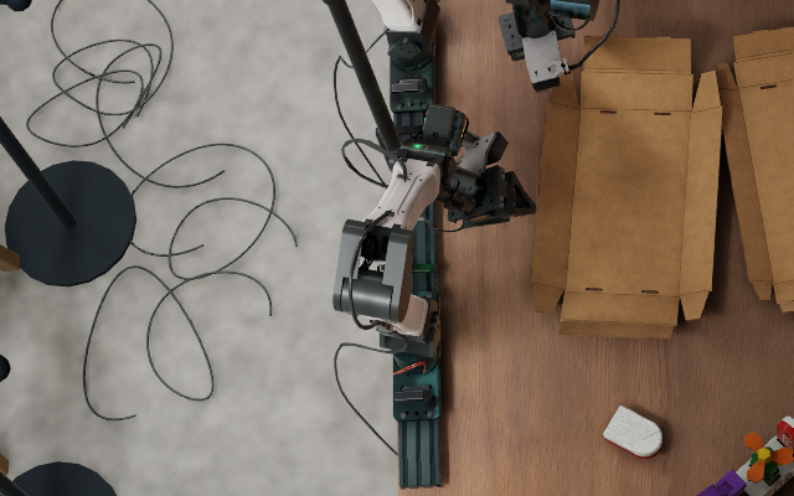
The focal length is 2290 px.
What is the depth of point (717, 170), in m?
3.430
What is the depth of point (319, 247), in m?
4.331
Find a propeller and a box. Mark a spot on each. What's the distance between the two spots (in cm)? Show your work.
Propeller: at (787, 458), depth ≈ 317.9 cm
Box: at (638, 191), depth ≈ 346.7 cm
Gap in the image plane ≈ 41.6 cm
Depth gap = 346.7 − 317.9 = 28.8 cm
Total distance = √(gap in the image plane² + depth gap²) = √(41.6² + 28.8²) = 50.6 cm
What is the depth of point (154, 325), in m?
4.324
